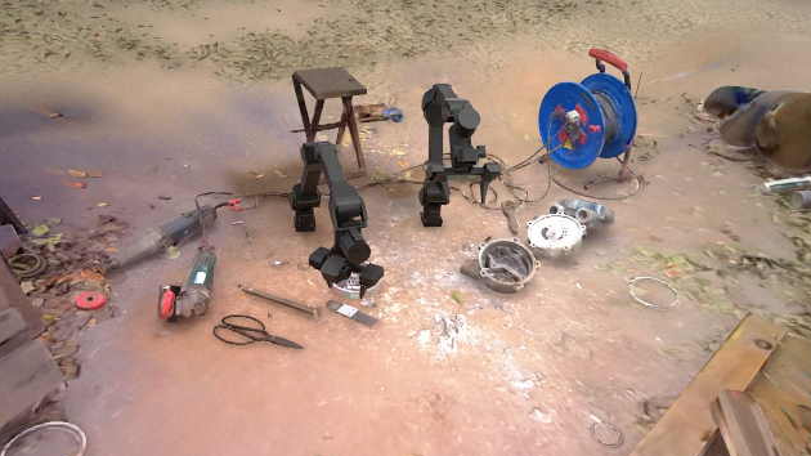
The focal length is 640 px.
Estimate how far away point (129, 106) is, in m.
2.579
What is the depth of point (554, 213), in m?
2.085
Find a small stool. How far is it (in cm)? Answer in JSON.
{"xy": [314, 84], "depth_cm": 206.4}
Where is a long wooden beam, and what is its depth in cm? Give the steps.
Location: (679, 432)
Endpoints: (666, 411), (711, 443)
Size in the image = √((711 - 666)² + (443 - 411)²) = 55 px
Actual size ≈ 11.2 cm
Depth = focal length × actual size / size in the image = 640 × 11.2 / 55 = 130.3 cm
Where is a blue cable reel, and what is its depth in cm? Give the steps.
Location: (592, 114)
Endpoints: (556, 162), (630, 88)
Size in the image = √((630 - 556)² + (162 - 88)²) = 105 px
Actual size ≈ 35.8 cm
Depth = focal length × actual size / size in the image = 640 × 35.8 / 105 = 218.2 cm
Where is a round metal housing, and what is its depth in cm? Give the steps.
Location: (512, 259)
Endpoints: (478, 247), (526, 285)
Size in the image = √((526 - 478)² + (285 - 247)²) = 61 px
Actual size ≈ 17.7 cm
Depth = focal length × actual size / size in the image = 640 × 17.7 / 61 = 185.7 cm
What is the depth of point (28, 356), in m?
1.257
